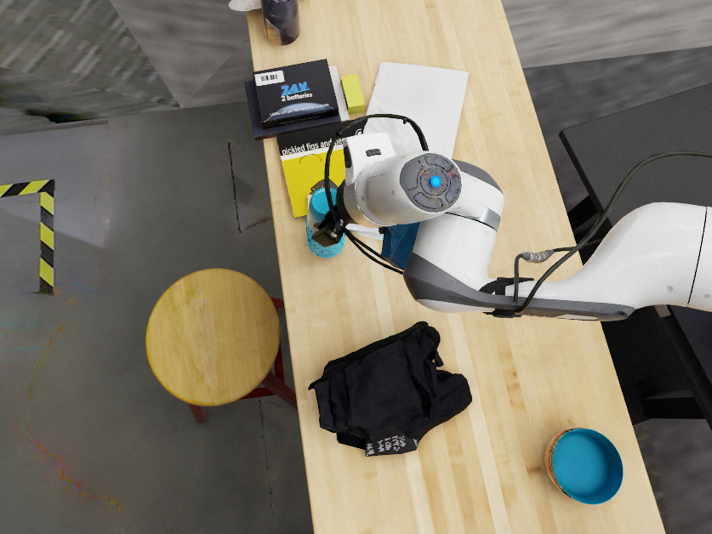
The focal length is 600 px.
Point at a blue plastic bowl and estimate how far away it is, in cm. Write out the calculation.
Pixel: (580, 462)
Edges: (557, 481), (617, 451)
Size in the image = sqrt((617 - 557)^2 + (481 - 451)^2) = 67 px
Actual size: about 11.5 cm
Distance = focal length * actual size / size in the image = 600 * 11.5 / 67 = 103.0 cm
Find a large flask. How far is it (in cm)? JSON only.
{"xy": [288, 30], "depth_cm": 132.3}
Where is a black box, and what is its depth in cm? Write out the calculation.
Pixel: (276, 104)
Edges: (257, 100), (333, 86)
Size in the image = sqrt((333 - 257)^2 + (100 - 86)^2) = 77 px
Actual size: about 16.2 cm
Distance = focal length * actual size / size in the image = 600 * 16.2 / 77 = 126.2 cm
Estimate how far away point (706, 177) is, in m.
1.321
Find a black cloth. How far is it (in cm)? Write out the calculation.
Pixel: (401, 374)
Edges: (367, 345), (414, 450)
Size in the image = sqrt((414 - 367)^2 + (450 - 345)^2) = 115 px
Actual size: about 19.7 cm
Distance = focal length * actual size / size in the image = 600 * 19.7 / 115 = 102.8 cm
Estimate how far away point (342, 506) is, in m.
1.054
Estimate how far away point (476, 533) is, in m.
1.038
